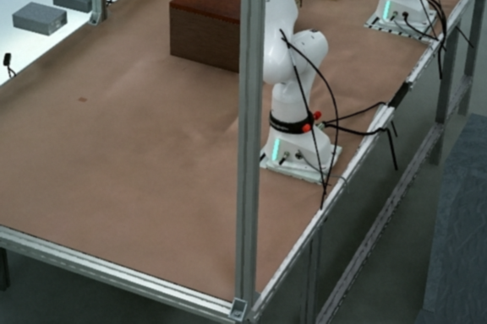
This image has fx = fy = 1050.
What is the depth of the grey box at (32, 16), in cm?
377.6
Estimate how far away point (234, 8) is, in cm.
361.9
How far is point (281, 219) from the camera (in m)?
2.968
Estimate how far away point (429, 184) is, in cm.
442.1
